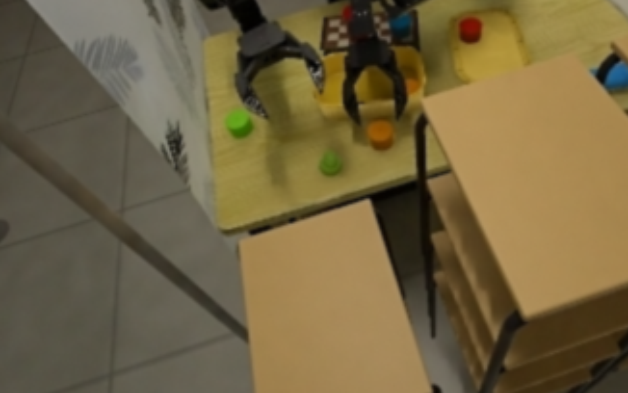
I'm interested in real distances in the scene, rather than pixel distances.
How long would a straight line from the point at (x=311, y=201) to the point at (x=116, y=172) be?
1418 mm
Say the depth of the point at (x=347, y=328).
699 mm
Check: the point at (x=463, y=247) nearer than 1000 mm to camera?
yes
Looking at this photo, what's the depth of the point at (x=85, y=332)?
1801 mm
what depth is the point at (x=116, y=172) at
2128 mm
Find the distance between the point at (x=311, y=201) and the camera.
967 mm
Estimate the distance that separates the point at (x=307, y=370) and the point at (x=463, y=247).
270 mm
